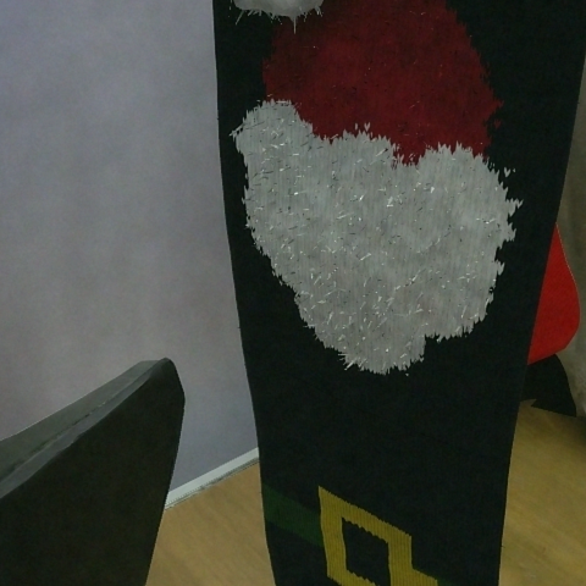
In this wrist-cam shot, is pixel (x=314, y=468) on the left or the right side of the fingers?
left
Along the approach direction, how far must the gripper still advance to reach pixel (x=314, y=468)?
0.015 m
